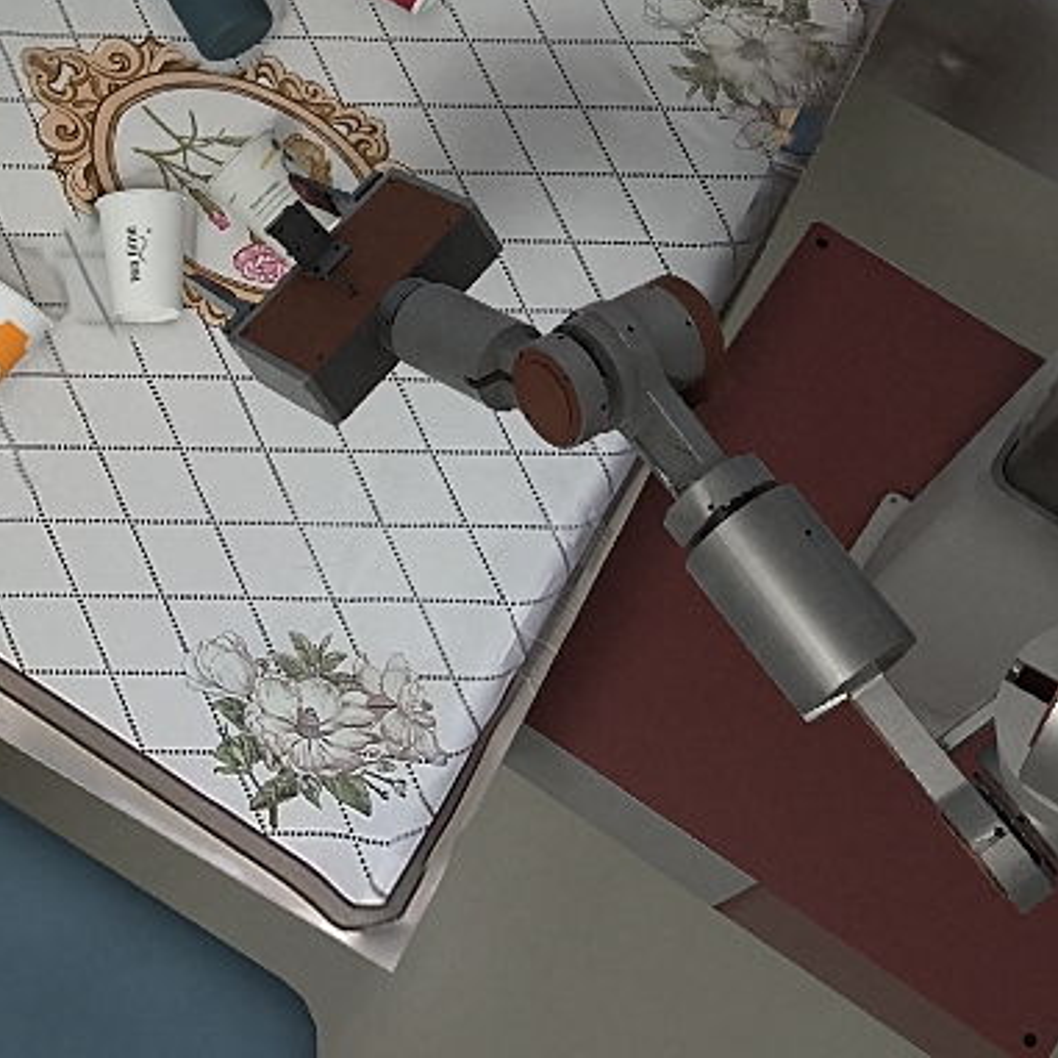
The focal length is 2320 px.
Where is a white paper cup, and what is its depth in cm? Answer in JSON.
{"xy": [154, 256], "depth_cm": 174.2}
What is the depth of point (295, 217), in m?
1.400
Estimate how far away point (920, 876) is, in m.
2.070
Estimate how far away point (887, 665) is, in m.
1.221
